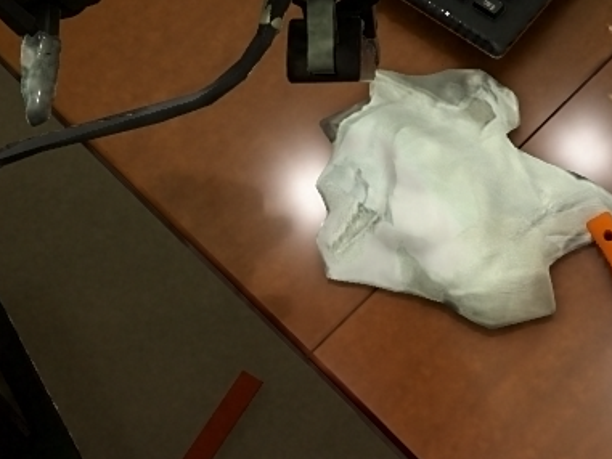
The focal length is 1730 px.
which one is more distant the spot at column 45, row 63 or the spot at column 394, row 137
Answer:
spot at column 394, row 137
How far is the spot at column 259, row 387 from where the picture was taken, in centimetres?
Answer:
165
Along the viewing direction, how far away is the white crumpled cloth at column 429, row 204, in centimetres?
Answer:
86
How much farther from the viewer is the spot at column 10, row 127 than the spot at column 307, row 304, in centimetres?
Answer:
93
